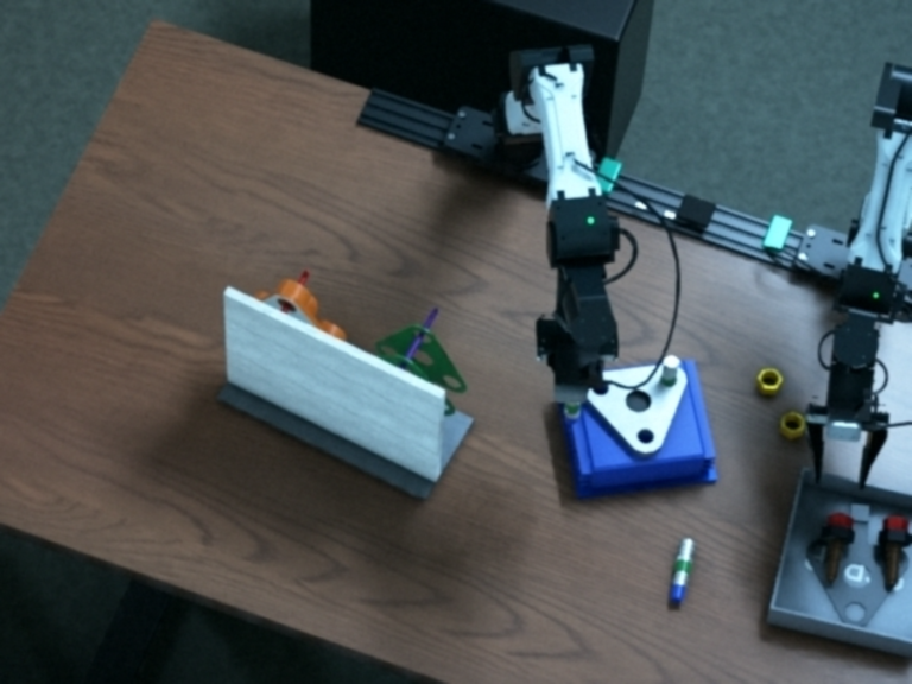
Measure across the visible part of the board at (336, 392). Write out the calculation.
Actual size ~ 33.8 cm
Opposite edges: (225, 337), (455, 452)
Apparent size = sqrt((455 - 225)**2 + (452 - 337)**2) = 257 px
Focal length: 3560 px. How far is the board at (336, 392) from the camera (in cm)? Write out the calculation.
Distance from the camera = focal length * actual size / apparent size = 3560 * 33.8 / 257 = 468.2 cm
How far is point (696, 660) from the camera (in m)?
4.511
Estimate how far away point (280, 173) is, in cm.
485.4
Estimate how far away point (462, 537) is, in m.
4.587
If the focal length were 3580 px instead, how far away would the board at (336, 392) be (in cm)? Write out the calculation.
Distance from the camera = focal length * actual size / apparent size = 3580 * 33.8 / 257 = 470.8 cm
